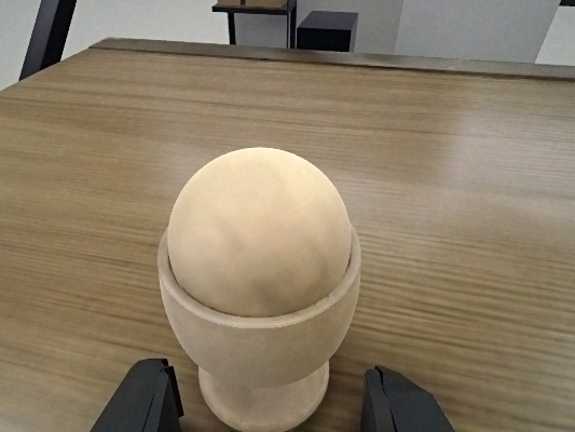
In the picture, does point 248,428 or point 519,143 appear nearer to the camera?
point 248,428

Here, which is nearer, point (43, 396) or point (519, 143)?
point (43, 396)

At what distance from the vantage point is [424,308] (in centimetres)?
14.7

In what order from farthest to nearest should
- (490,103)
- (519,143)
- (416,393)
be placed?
(490,103) → (519,143) → (416,393)

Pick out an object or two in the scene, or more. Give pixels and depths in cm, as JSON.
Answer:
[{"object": "wooden cup", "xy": [240, 389], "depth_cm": 11.1}, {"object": "wooden ball", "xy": [281, 212], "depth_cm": 7.0}]

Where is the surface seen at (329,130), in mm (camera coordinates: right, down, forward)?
(28, -57, 258)

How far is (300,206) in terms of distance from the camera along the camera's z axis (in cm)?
7.2

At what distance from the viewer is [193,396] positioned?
119 mm

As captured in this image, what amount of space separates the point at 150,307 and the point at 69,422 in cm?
4.4

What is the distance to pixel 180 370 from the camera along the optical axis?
0.125 metres

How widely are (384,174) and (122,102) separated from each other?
20.4 cm

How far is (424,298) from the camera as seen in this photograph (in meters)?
0.151

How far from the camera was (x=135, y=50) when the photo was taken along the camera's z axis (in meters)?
0.388

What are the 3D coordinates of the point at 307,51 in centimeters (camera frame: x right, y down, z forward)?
(2.0, -16.6, 38.9)

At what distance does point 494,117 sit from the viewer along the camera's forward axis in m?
0.277

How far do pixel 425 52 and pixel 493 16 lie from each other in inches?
11.12

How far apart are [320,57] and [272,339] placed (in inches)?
13.73

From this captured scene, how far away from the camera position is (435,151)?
0.782 feet
